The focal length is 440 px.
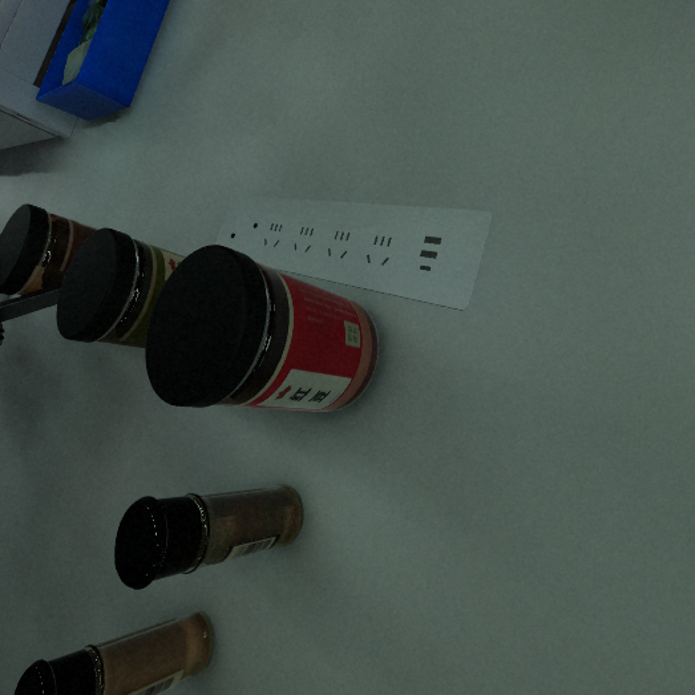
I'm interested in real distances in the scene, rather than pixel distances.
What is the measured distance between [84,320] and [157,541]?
0.16m

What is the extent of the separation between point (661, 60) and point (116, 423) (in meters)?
0.56

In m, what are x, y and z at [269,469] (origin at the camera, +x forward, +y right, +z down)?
(0.357, -0.056, 0.080)

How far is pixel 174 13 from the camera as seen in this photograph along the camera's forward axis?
2.125 feet

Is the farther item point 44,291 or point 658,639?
point 44,291

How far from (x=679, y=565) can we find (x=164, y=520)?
0.24 meters

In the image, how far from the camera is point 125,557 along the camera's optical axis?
0.845 ft

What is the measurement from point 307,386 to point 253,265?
0.251 ft

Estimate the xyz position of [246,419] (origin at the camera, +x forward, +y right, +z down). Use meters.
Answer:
(0.382, -0.080, 0.047)

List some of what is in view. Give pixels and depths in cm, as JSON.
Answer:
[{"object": "blue box", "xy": [117, 49], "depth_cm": 63.3}, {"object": "jar", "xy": [310, 348], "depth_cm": 24.9}]

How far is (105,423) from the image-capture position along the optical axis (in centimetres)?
52.2

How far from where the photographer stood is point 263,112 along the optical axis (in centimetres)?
44.2

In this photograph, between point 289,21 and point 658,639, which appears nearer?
point 658,639

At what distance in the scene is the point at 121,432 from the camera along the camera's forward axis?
19.61 inches

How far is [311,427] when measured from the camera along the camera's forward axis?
33.7cm

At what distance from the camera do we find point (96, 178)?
69.8cm

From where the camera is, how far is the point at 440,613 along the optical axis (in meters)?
0.26

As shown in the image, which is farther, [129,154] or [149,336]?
[129,154]
